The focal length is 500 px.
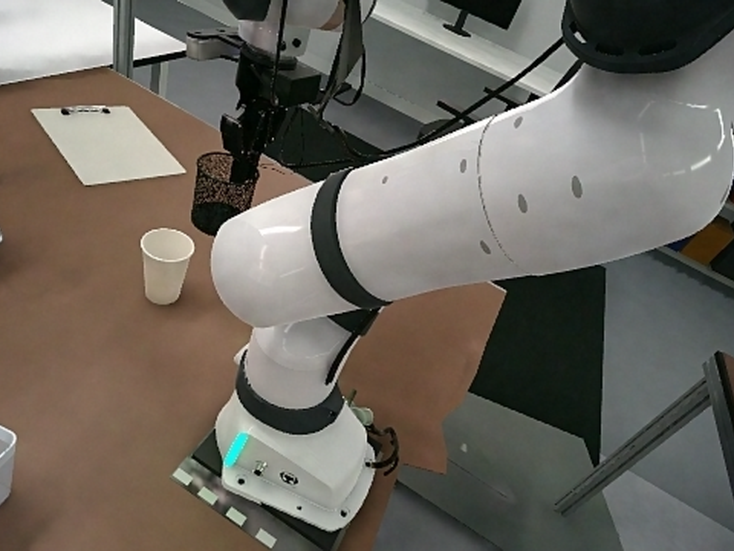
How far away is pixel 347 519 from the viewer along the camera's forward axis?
2.016 feet

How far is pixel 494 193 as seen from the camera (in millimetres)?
296

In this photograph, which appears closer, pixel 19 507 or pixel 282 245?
pixel 282 245

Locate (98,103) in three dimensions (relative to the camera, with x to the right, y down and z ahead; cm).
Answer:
(-66.3, -42.4, 119.4)

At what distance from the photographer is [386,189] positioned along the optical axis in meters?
0.355

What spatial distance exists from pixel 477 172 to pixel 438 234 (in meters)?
0.048

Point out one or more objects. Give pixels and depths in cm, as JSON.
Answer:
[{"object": "black mesh pen holder", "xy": [211, 225], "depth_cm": 71.5}, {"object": "white clipboard", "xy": [113, 155], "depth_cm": 104.9}]

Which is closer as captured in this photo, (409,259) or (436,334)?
(409,259)

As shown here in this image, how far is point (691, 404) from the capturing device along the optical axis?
1308 mm

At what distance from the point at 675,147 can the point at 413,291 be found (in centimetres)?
19.4

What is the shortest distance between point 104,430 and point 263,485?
0.214m

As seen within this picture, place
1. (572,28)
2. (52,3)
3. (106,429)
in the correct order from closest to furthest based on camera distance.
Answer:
1. (572,28)
2. (106,429)
3. (52,3)

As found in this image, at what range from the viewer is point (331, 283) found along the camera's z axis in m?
0.376

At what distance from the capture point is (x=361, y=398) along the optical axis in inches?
31.32

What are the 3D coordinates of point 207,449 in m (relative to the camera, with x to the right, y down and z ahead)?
(-0.203, 0.220, 0.622)

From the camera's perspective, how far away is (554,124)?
0.277m

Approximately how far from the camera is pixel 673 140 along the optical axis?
246 mm

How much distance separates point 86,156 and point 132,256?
32.1 centimetres
